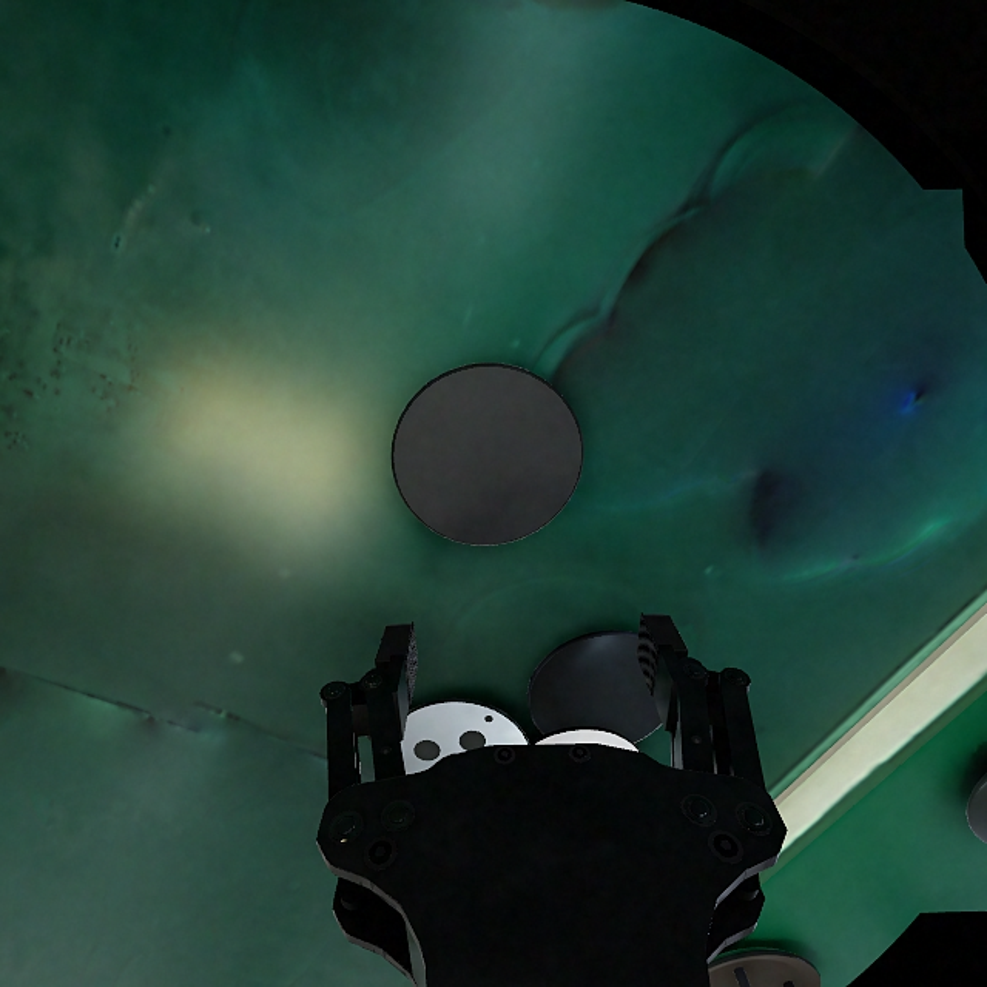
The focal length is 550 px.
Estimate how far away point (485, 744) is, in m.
0.227
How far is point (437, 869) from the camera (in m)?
0.100
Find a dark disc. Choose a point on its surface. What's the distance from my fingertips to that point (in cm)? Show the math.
Where the fingertips would meet: pixel (526, 633), depth ≈ 17.7 cm
Dark disc: pixel (500, 426), depth ≈ 17.7 cm
Ahead = object depth - fingertip depth = 17.7 - 17.7 = 0.0 cm
Right of the fingertips ≈ -0.8 cm
Down from the fingertips ≈ -6.6 cm
Straight-line distance = √(ahead² + right² + down²) = √(0.0² + (-0.8)² + (-6.6)²) = 6.6 cm
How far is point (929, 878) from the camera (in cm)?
29.2
